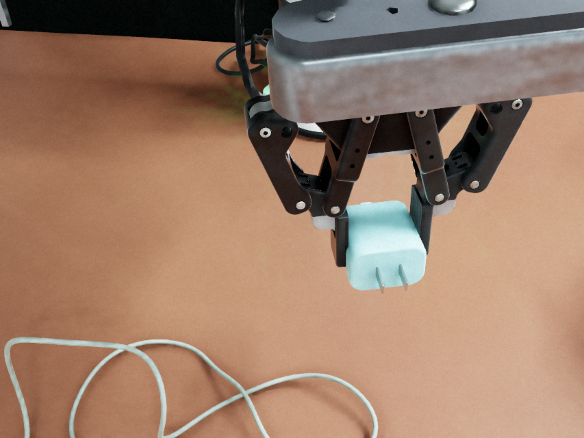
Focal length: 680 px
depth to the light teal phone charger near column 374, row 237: 14.6 inches
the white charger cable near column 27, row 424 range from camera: 18.3 inches
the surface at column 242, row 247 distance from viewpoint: 25.4 inches
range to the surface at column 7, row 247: 26.6 inches
